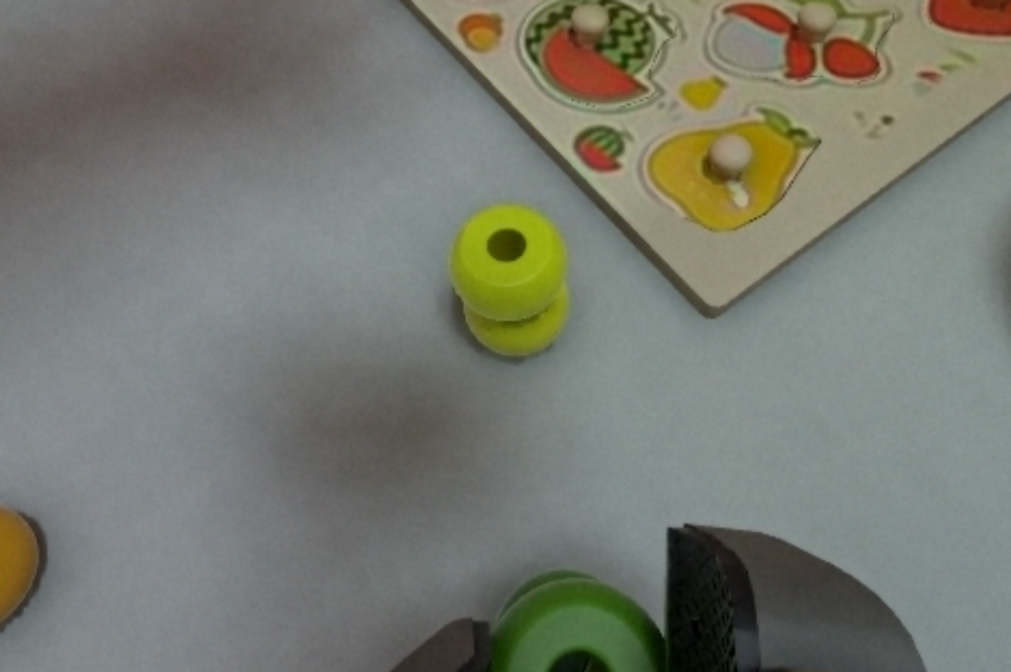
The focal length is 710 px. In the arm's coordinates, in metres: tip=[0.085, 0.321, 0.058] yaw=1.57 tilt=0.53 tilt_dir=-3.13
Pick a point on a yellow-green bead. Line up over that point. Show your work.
Yellow-green bead: pixel (490, 246)
Where the gripper would land: (567, 664)
Error right in the image ≈ -0.020 m
Error up in the image ≈ 0.095 m
Image right, in the arm's axes = (cos(yaw), sin(yaw)) = (cos(1.57), sin(1.57)) = (0.001, 1.000)
Image up, in the arm's axes = (-sin(yaw), cos(yaw)) = (-1.000, 0.001)
Move = error right × image right + error up × image up = -0.020 × (0.001, 1.000) + 0.095 × (-1.000, 0.001) = (-0.095, -0.020) m
Target = tip + move = (0.085, 0.321) + (-0.095, -0.020) = (-0.010, 0.301) m
Length of the move = √((-0.095)² + (-0.020)²) = 0.097 m
Lined up already (within 0.02 m)? 0.097 ≥ 0.02, so no
